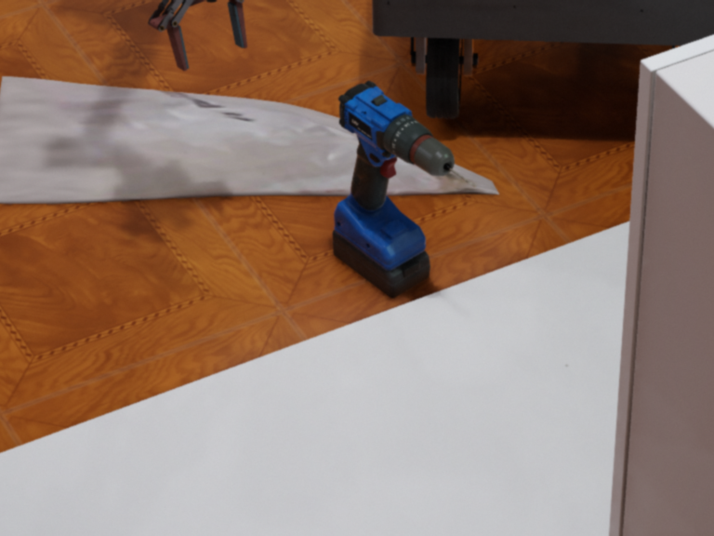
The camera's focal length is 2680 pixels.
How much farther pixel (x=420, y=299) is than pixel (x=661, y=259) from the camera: 1.2m.
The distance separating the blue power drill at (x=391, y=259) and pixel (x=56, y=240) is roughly 0.5m.
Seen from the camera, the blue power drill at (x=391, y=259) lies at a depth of 3.5m.
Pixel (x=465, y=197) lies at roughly 3.7m from the camera.
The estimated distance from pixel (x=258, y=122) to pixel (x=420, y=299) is 0.4m.
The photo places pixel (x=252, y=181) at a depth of 3.7m.
